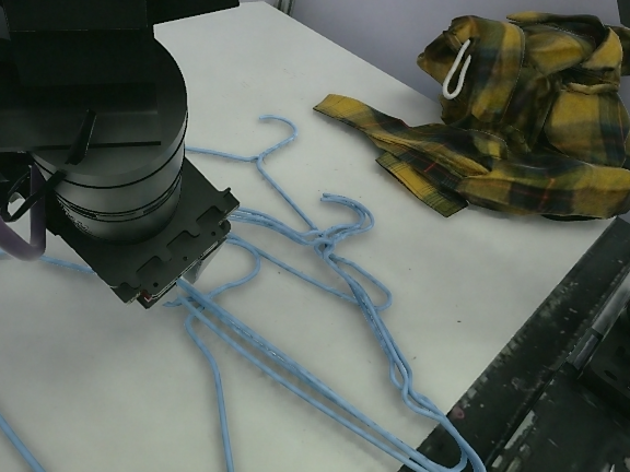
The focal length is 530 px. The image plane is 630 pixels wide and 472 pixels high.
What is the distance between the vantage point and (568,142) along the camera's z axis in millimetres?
614

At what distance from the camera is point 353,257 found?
0.50 meters

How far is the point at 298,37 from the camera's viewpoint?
0.89m

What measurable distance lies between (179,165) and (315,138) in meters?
0.45

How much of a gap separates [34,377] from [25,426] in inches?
1.31

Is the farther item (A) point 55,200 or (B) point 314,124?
(B) point 314,124

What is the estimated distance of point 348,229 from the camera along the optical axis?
1.661ft

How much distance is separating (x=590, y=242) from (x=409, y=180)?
22.8cm

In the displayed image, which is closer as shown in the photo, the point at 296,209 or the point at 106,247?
the point at 106,247

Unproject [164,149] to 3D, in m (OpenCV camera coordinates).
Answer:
(-0.050, -0.029, 0.175)

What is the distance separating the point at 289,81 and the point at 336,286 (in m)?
0.40

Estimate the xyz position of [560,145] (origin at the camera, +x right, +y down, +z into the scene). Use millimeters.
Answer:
(285, -105, 620)

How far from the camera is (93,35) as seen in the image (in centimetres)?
13.6

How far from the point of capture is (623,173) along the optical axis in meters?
0.58

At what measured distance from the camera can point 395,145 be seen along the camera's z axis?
2.114ft

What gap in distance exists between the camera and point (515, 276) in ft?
1.77

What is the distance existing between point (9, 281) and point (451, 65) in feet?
1.83

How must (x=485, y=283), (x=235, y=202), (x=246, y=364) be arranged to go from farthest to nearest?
(x=485, y=283), (x=246, y=364), (x=235, y=202)

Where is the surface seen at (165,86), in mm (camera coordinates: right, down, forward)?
(-51, -51, 180)

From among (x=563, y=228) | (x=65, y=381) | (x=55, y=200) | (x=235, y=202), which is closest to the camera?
(x=55, y=200)

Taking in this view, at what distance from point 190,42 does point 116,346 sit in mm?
543

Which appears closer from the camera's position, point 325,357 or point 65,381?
point 65,381

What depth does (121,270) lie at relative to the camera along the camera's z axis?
26.1 cm
